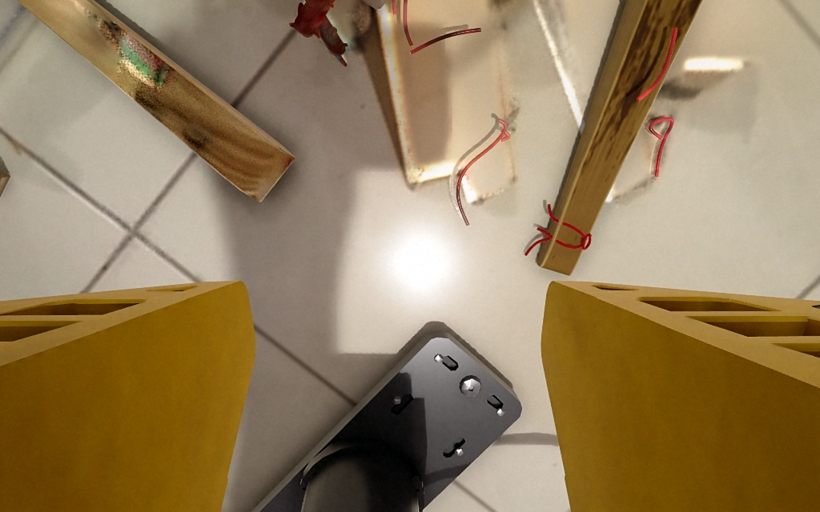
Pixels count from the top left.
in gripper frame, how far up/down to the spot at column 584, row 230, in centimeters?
Move 6 cm down.
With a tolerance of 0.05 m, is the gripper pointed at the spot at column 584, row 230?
No.
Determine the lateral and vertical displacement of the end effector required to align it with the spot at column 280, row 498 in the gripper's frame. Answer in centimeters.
Shift 7 cm left and 20 cm down.
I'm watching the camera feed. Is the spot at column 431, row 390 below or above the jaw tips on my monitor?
In the image, the spot at column 431, row 390 is below the jaw tips.
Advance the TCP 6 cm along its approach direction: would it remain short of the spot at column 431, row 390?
Yes.
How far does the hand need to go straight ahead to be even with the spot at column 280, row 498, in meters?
That'd be 0.12 m.
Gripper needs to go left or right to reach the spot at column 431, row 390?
From what I can see, right.
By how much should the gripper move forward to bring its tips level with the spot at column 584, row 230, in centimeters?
The spot at column 584, row 230 is 17 cm ahead.
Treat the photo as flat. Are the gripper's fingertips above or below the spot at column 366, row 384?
The gripper's fingertips appear above the spot at column 366, row 384 in the photo.
